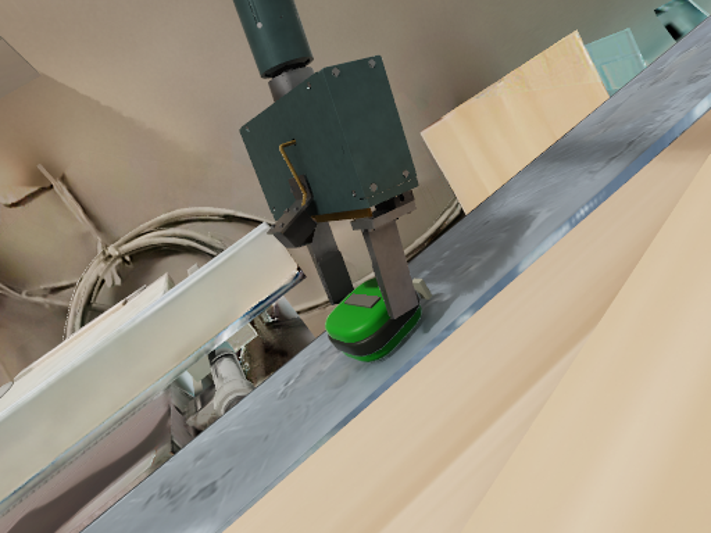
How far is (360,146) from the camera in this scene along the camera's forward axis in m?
0.264

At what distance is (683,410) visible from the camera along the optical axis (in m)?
0.160

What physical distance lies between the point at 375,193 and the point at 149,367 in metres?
0.405

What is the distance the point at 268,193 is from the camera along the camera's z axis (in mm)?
381

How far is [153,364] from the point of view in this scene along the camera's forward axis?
537 mm

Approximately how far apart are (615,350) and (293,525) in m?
0.183

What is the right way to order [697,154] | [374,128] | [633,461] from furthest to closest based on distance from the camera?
[697,154], [374,128], [633,461]

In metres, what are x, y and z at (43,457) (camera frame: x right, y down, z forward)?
(-0.353, 0.216, 0.506)

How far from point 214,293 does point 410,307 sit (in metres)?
0.313

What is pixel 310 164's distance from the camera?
303 millimetres

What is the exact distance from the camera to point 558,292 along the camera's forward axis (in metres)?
0.275

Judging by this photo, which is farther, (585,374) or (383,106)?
(383,106)

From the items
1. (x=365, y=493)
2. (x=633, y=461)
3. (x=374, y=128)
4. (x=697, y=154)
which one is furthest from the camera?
(x=697, y=154)

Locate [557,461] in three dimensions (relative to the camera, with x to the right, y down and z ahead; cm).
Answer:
(7.7, 7.4, 17.0)

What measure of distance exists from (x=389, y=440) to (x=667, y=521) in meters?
0.138

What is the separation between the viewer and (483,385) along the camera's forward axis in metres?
0.245

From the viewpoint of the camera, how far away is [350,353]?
345 mm

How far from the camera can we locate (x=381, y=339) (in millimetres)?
331

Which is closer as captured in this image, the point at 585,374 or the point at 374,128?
the point at 585,374

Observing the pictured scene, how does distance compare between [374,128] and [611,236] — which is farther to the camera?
[611,236]

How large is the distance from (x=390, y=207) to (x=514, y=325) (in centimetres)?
10.6

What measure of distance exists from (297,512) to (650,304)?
20.7cm

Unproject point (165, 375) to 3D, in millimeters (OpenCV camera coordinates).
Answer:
(-231, 133, 544)
